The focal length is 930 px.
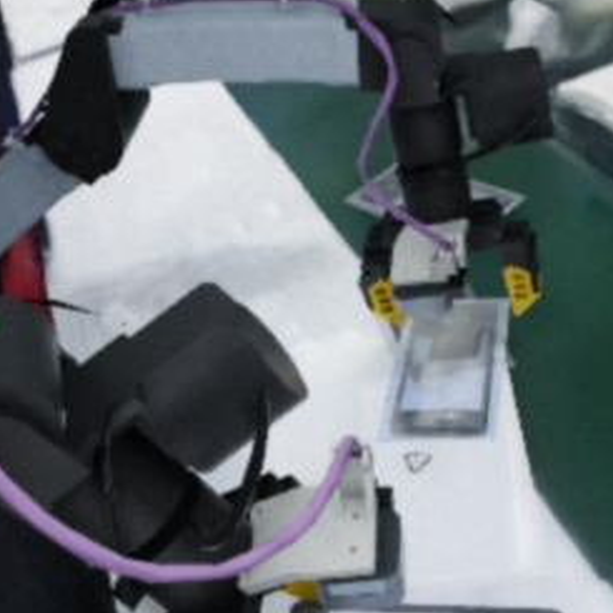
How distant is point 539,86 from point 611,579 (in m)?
0.349

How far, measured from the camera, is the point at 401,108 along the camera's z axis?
26.65 inches

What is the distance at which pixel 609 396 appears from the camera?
28.70 inches

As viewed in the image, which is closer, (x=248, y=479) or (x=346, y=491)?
(x=248, y=479)

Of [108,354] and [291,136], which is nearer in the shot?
[108,354]

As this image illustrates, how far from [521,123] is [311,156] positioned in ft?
1.669

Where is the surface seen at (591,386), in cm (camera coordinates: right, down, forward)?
(22.9, 6.4, 74.2)

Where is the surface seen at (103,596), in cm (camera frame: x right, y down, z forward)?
(-23.5, 33.8, 116.2)

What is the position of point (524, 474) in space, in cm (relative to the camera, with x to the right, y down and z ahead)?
(15.9, 12.2, 68.5)

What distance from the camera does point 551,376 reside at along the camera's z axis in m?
0.762

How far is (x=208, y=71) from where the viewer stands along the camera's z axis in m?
0.688

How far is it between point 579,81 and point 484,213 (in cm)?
42.3

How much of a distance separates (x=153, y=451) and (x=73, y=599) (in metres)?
0.742

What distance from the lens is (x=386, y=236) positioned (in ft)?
2.466

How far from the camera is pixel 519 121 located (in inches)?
27.04

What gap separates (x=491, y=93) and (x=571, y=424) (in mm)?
261

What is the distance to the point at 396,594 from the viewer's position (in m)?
0.455

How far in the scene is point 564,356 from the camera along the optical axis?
2.546ft

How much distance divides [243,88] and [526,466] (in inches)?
33.52

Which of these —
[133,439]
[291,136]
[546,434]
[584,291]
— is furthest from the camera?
[291,136]

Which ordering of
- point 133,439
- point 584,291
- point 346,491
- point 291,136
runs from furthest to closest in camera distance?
point 291,136 → point 584,291 → point 346,491 → point 133,439

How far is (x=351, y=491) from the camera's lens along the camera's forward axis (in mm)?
474

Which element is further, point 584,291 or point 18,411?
point 584,291
